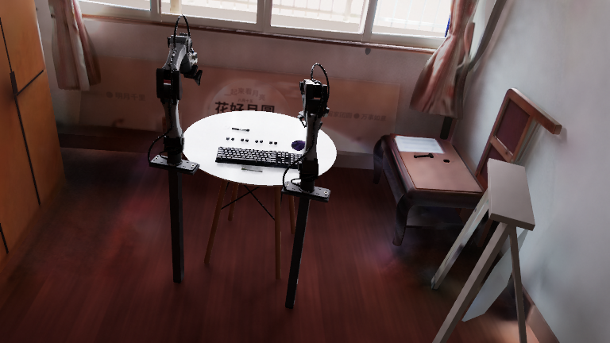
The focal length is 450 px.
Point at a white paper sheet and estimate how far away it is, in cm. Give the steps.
Pixel: (404, 144)
Edges: (397, 143), (439, 145)
Apparent span = √((439 − 397)² + (145 − 143)²) = 42 px
Actual span ≈ 31.4 cm
Depth = focal length × actual span / apparent span = 450 × 31.4 / 42 = 336.4 cm
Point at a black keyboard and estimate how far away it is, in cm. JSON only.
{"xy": [252, 157], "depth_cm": 219.2}
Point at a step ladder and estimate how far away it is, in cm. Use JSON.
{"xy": [511, 192], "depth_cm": 185.7}
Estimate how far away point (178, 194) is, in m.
2.138
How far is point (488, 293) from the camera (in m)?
2.270
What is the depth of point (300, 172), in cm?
195.7
